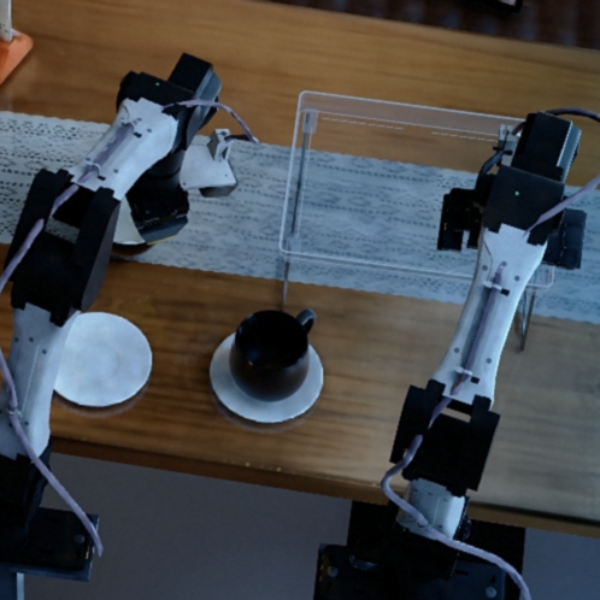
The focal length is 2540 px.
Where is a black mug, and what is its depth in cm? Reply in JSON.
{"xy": [282, 371], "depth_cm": 288.1}
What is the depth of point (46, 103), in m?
3.19
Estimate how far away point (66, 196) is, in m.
2.58
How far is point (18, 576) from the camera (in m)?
2.90
